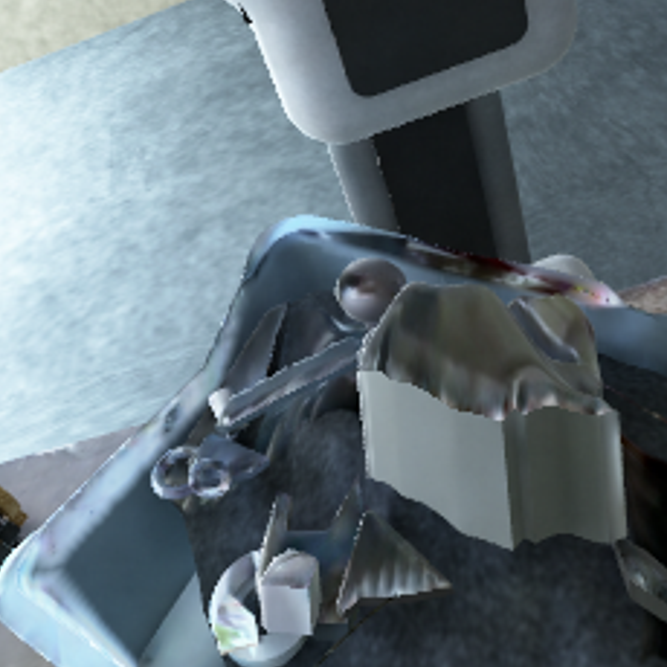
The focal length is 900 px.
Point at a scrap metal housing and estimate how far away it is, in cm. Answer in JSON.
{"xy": [532, 439], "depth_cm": 30.7}
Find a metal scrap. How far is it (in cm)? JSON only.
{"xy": [311, 578], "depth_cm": 34.2}
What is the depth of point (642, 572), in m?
0.316
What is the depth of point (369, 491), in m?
0.400
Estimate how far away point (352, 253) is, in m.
0.495
